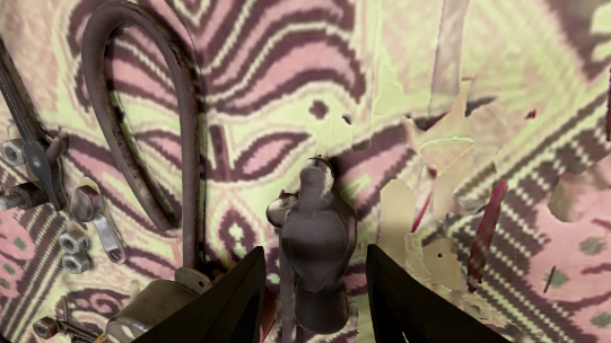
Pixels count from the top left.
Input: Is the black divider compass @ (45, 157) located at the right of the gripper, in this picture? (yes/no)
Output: no
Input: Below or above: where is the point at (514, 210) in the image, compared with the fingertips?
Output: above
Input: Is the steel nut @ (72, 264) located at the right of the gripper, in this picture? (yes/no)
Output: no
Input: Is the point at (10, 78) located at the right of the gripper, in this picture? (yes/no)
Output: no
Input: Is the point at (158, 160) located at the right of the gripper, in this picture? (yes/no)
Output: no
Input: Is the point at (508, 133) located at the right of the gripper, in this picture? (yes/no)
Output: yes
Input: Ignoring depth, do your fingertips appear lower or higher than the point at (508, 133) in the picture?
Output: lower
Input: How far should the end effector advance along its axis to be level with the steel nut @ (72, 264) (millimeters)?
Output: 47
